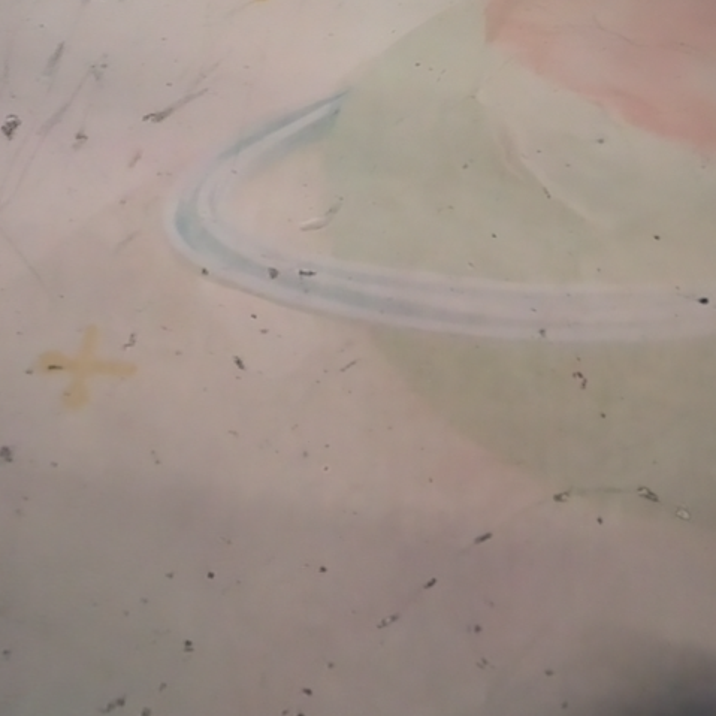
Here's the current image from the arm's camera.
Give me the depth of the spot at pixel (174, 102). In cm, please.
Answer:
31.1 centimeters
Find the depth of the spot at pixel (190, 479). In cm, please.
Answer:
25.1 centimeters
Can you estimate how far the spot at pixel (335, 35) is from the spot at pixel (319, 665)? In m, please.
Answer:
0.194 meters
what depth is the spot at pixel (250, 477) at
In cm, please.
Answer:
25.3 centimeters
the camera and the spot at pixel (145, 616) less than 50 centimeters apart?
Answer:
Yep
